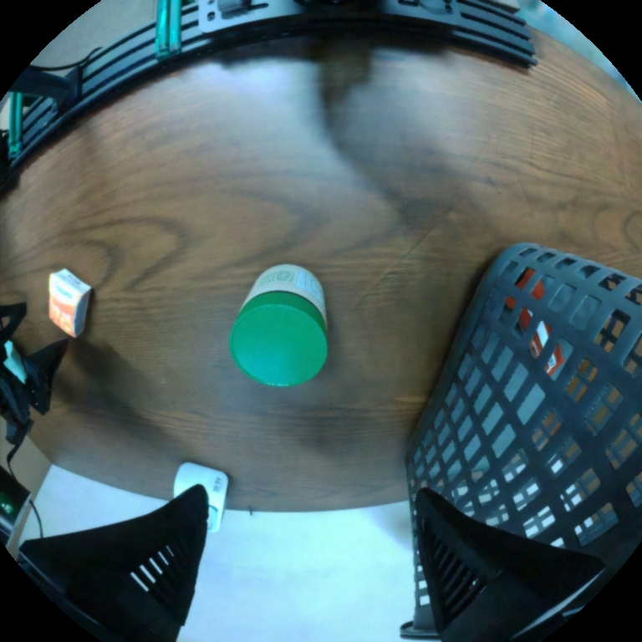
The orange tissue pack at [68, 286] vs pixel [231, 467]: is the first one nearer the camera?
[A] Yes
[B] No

A

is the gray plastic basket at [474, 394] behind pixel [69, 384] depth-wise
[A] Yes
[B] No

B

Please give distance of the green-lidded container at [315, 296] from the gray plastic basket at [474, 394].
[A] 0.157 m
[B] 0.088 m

A

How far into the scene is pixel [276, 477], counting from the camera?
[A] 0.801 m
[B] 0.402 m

B

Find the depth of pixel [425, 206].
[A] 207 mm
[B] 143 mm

A

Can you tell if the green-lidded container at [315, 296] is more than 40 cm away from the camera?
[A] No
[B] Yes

A

